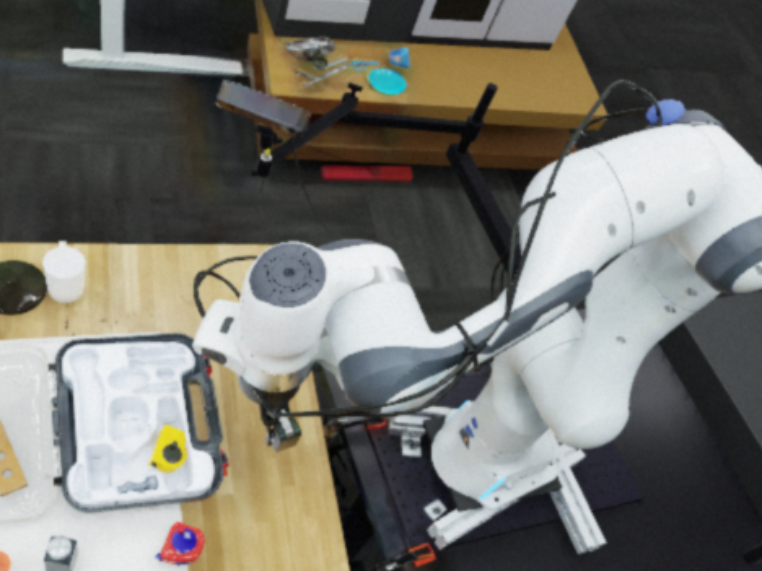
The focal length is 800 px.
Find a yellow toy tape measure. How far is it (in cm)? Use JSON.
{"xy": [168, 461], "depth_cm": 118.1}
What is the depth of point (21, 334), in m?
1.431
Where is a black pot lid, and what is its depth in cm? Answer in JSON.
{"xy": [18, 296], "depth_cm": 145.8}
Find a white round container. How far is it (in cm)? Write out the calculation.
Position in the image: (67, 288)
Opposite edges: (63, 241), (63, 302)
Apparent span = 302 - 241 = 61 px
Actual span ≈ 11.3 cm
Distance from the camera = focal length × actual span / apparent span = 800 × 11.3 / 61 = 148.2 cm
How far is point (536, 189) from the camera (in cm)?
77.9
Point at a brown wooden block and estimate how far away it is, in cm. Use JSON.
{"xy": [4, 485], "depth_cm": 113.8}
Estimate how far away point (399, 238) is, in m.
2.758
